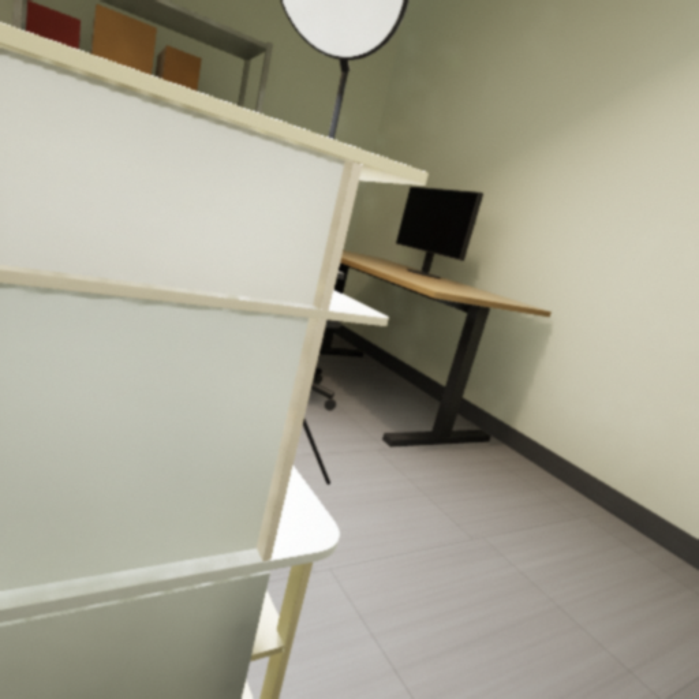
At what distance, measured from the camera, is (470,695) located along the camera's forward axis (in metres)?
1.019

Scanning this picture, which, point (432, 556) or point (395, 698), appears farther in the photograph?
point (432, 556)

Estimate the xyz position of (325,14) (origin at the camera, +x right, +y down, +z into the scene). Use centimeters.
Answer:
(-5.8, -80.7, 114.0)

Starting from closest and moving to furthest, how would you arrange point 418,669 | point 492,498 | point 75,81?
point 75,81 → point 418,669 → point 492,498

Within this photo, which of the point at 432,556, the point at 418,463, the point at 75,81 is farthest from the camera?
the point at 418,463

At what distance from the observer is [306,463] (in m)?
1.814

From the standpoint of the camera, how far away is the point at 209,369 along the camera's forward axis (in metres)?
0.400

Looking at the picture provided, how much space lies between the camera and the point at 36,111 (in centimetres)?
28.8

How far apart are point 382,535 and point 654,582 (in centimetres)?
94.8

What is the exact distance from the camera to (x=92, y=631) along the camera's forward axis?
1.322ft

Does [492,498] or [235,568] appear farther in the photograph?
[492,498]

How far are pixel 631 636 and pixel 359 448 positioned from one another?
3.621ft

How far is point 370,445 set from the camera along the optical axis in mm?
2097

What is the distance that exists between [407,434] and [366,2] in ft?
5.467

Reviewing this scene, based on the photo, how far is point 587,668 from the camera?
1.168m

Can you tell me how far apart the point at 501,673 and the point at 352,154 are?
1203 millimetres

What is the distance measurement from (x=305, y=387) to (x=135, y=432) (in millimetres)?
145

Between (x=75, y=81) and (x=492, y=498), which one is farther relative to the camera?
(x=492, y=498)

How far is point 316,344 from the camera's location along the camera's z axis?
1.387 feet

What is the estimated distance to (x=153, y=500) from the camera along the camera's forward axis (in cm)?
41.6

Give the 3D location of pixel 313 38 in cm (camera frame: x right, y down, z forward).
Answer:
(-9.1, -78.1, 119.1)

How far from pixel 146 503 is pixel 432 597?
3.586ft

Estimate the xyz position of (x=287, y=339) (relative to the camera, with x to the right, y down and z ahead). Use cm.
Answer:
(-5.6, -0.9, 42.6)
